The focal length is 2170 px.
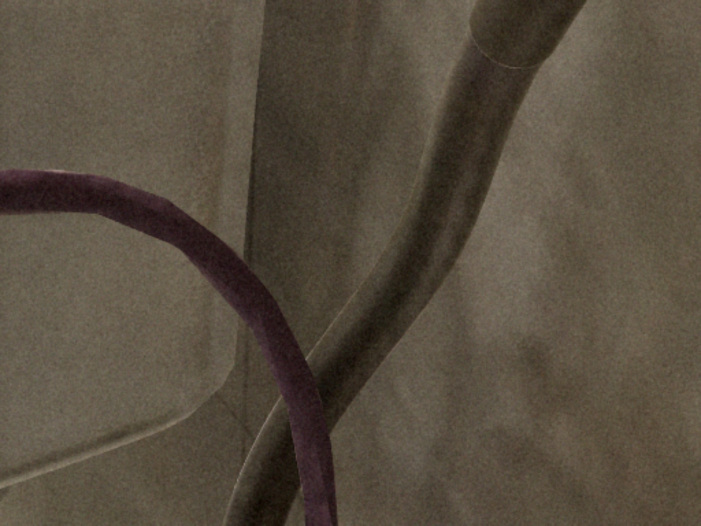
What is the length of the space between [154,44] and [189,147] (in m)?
0.042

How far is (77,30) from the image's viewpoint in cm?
54.7

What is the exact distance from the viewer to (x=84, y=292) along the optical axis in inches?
24.13

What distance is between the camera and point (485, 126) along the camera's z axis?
378 mm

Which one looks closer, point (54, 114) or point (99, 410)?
point (54, 114)

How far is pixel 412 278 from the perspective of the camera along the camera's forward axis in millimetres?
435

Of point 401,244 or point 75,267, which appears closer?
point 401,244

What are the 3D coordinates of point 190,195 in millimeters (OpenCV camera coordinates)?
(-45, -19, 612)

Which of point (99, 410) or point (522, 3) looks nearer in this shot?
point (522, 3)

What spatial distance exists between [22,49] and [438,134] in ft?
0.595

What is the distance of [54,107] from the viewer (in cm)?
56.0

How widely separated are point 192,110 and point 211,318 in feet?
0.289

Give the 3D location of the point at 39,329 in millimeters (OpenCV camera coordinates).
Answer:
(-88, 19, 613)

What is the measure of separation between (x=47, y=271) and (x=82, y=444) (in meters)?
0.077

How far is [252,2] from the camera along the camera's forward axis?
1.919 ft

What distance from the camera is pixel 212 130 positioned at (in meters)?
0.601

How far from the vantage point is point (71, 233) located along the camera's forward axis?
594 millimetres

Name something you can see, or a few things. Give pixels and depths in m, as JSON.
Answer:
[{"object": "flexible water supply hose", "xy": [501, 86], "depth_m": 0.363}]
